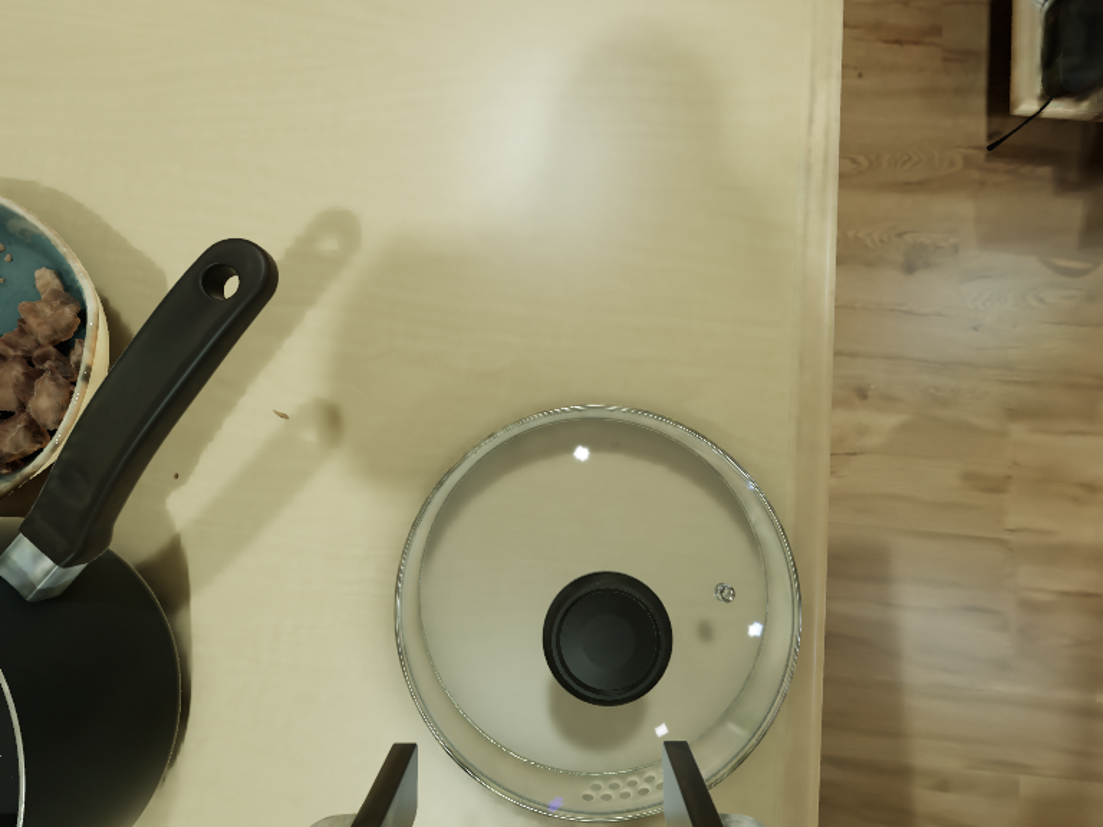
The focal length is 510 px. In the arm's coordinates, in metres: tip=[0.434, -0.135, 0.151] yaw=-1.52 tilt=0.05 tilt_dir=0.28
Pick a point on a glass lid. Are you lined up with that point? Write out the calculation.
Glass lid: pixel (634, 520)
Going straight down, the gripper lands at: (546, 659)
Gap right in the image: about 0.042 m
Gap up in the image: about 0.064 m
Image right, in the arm's axes = (cos(yaw), sin(yaw)) = (cos(-1.52), sin(-1.52)) = (0.051, -0.999)
Image up, in the arm's axes = (-sin(yaw), cos(yaw)) = (0.999, 0.051)
Move = gap right * image right + gap up * image up = 0.042 * (0.051, -0.999) + 0.064 * (0.999, 0.051) = (0.066, -0.039) m
New position = tip + move = (0.434, -0.135) + (0.066, -0.039) = (0.500, -0.174) m
Distance to move = sqrt(0.066^2 + (-0.039)^2) = 0.077 m
Lined up (within 0.02 m)? 0.077 >= 0.02, so no
